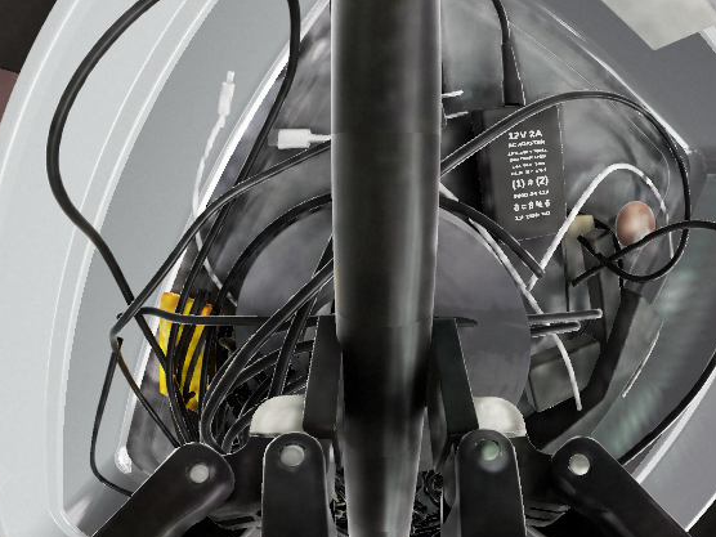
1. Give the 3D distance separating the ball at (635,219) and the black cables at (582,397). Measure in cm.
13.5
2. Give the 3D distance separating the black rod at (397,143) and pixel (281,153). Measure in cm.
17.3
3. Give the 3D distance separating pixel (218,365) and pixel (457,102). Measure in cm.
22.6
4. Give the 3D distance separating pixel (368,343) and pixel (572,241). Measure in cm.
21.4
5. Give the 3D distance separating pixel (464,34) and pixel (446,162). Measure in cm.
13.5
